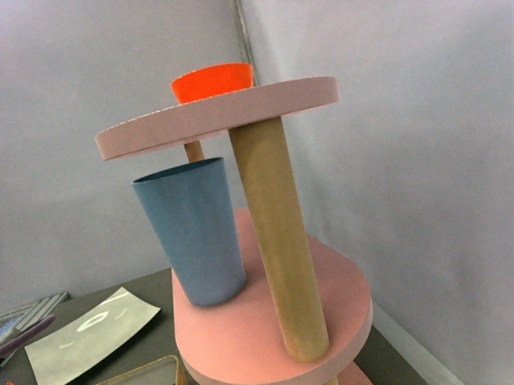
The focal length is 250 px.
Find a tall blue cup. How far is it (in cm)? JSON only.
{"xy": [175, 205], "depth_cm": 20.5}
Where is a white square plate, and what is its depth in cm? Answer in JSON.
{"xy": [114, 331], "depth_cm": 54.0}
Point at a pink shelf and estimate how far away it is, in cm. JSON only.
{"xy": [290, 316], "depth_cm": 15.5}
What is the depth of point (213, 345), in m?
0.195
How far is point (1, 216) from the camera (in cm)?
71.6
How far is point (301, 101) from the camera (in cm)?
13.0
